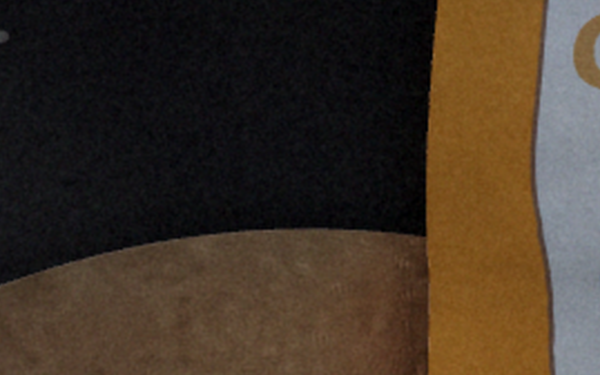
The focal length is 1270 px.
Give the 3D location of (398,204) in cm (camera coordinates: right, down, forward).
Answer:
(1.3, 0.2, 17.4)

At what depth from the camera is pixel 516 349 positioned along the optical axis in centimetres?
14.2

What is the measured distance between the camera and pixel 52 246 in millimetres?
171

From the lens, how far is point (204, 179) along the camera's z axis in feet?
0.580

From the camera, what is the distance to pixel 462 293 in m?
0.146

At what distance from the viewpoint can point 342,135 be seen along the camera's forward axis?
18.0cm

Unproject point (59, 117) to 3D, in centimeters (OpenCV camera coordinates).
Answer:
(-3.4, -1.0, 18.3)

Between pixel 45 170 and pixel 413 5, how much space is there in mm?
60

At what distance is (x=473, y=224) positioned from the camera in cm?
15.6

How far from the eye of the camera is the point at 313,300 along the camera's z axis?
0.506 feet

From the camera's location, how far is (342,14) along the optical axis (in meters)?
0.193

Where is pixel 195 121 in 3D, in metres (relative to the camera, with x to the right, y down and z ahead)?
(-0.015, -0.009, 0.182)

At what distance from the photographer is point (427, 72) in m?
0.186
